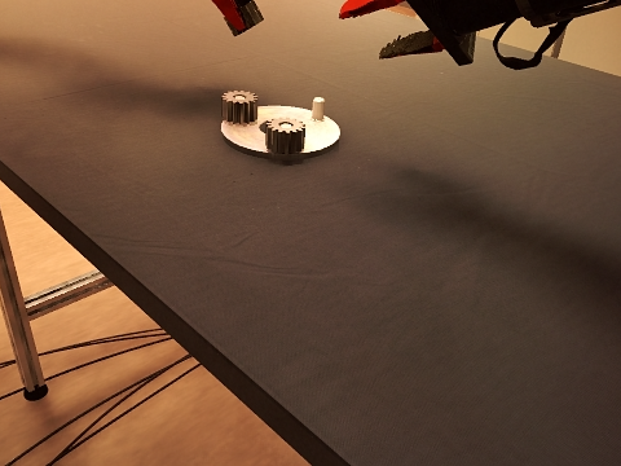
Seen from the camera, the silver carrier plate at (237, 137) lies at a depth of 667 mm.
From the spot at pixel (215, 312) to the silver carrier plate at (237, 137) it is 285 mm.
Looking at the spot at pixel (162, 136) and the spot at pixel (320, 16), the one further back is the spot at pixel (320, 16).
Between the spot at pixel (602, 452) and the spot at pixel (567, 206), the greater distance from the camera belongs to the spot at pixel (567, 206).
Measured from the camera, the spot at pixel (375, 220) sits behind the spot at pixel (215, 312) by 119 mm.
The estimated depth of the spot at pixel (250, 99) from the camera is 695 mm.
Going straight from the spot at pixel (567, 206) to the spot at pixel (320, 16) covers 761 mm.
